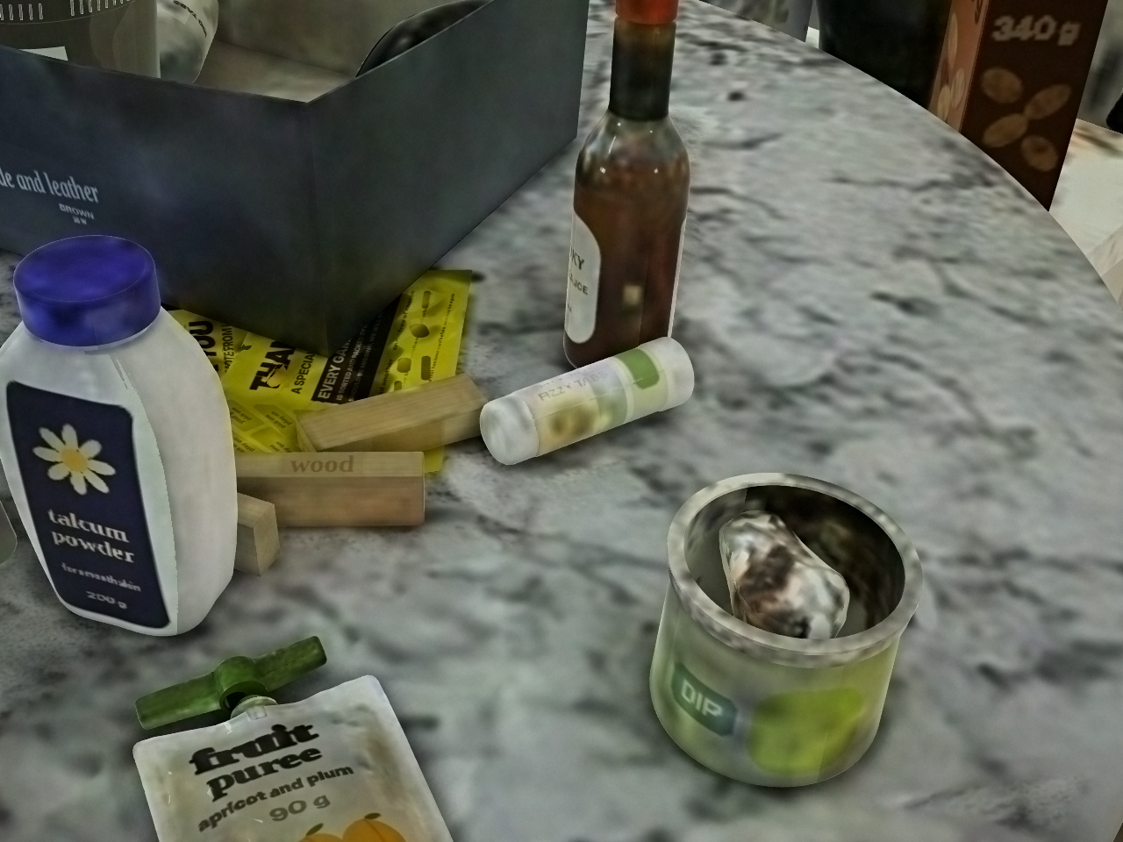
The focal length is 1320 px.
1. In this picture, how far from the camera is the open container @ (815, 630)?
I'd say 0.410 metres.
2. In this picture, how far from the camera is the small white cylinder @ (565, 414)?
I'd say 0.532 metres.
3. In this picture, how far from the camera is the brown sauce bottle @ (640, 203)?
I'd say 0.532 metres.
4. Determine whether the open container @ (815, 630) is narrower than 0.036 metres.
Nope
5. Any idea how wide the small white cylinder @ (565, 414) is?
I'd estimate 0.028 metres.
6. What's your best estimate of how long the small white cylinder @ (565, 414) is?
0.094 metres end to end.
